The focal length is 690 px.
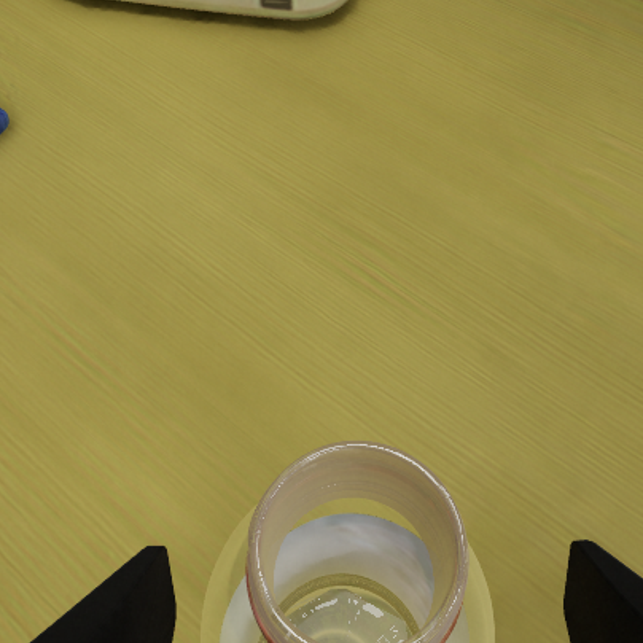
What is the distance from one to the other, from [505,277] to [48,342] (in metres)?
0.242

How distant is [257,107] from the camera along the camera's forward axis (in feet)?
1.438

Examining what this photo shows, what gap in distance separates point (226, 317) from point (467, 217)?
0.146 metres

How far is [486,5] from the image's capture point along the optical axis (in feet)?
1.567

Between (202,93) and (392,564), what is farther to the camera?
(202,93)

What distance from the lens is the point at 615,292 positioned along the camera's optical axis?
35.7cm

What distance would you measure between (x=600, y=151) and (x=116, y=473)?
32.3 centimetres

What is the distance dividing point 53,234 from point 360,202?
0.176m

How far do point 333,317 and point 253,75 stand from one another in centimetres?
19.4

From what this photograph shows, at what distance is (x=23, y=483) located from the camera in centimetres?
32.4

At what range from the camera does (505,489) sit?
310 millimetres

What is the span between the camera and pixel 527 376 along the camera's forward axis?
336mm

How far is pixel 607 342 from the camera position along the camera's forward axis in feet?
1.124

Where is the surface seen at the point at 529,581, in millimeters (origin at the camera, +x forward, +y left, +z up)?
(290, -87, -109)

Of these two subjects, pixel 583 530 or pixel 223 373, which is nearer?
pixel 583 530

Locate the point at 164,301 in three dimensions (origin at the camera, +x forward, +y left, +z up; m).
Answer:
(0.369, 0.083, 0.011)

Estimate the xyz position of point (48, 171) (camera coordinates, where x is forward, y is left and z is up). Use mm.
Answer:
(420, 166, 92)

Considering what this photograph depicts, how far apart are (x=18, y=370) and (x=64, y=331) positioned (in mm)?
29

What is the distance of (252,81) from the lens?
450 millimetres

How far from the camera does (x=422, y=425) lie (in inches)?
12.86

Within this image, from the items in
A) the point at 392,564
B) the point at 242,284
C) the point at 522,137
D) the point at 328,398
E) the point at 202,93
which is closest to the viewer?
the point at 392,564

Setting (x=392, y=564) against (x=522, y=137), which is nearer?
(x=392, y=564)

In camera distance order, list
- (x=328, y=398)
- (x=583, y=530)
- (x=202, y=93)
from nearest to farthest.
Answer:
(x=583, y=530) → (x=328, y=398) → (x=202, y=93)
